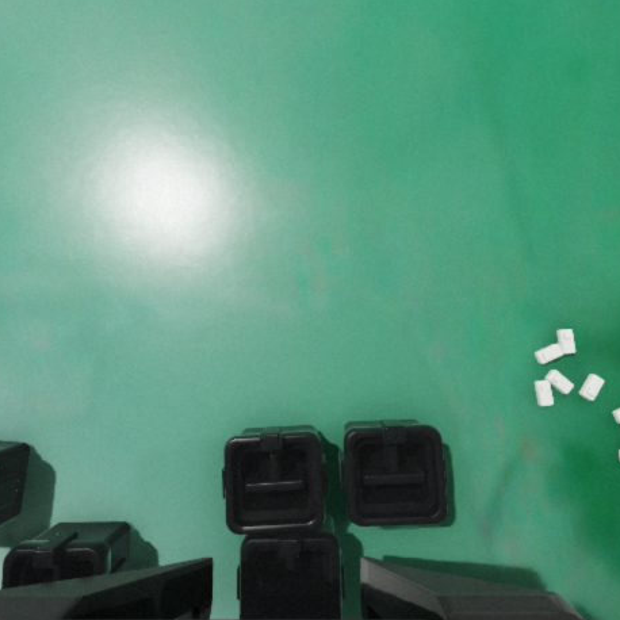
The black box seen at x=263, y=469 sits 5.7 inches from the camera.
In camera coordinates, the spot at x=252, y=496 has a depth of 5.7 inches.
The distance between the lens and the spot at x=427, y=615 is 2.6 inches.
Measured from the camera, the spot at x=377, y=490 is 5.6 inches away.
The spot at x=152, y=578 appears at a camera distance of 3.2 inches.
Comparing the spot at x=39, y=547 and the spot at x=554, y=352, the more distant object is the spot at x=554, y=352.
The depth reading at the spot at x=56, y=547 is 5.0 inches.
